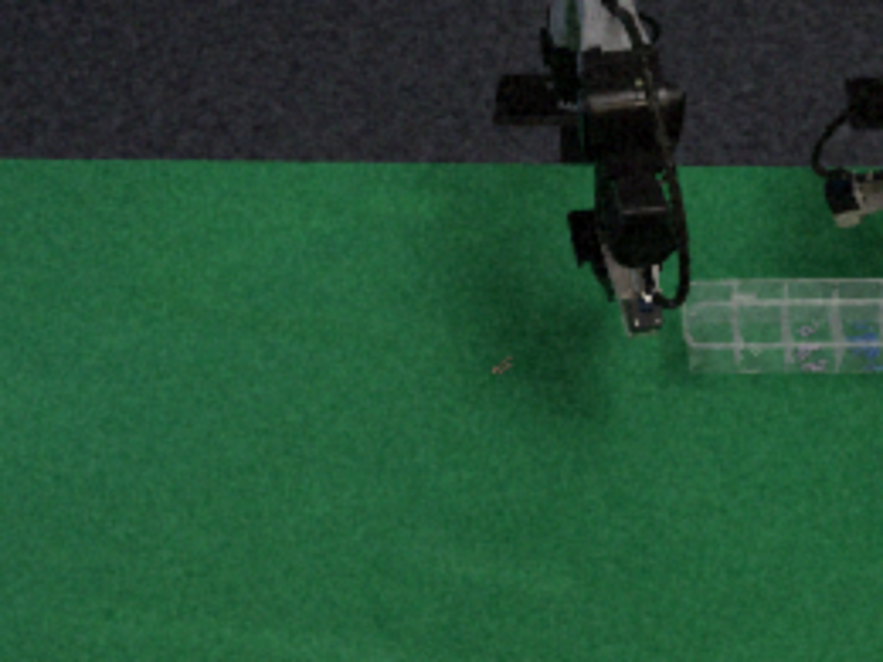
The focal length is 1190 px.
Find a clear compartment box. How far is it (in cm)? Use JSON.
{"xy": [776, 324], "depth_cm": 117.1}
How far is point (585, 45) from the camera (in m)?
1.019
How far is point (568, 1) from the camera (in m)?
1.267
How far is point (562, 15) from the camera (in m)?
1.327
